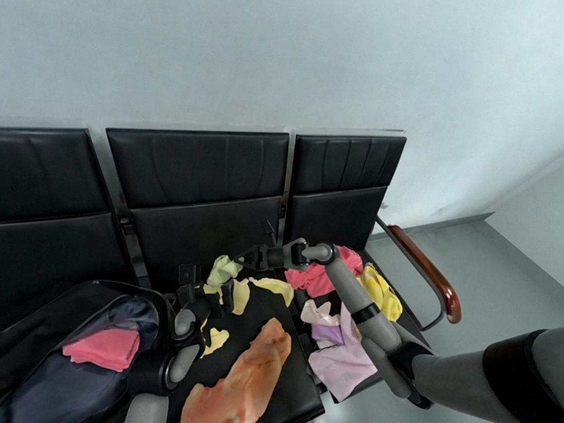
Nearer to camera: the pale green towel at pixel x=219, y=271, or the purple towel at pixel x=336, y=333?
The pale green towel
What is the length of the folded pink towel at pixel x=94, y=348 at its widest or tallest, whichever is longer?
~8.2in
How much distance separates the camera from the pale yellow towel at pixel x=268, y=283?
~34.4in
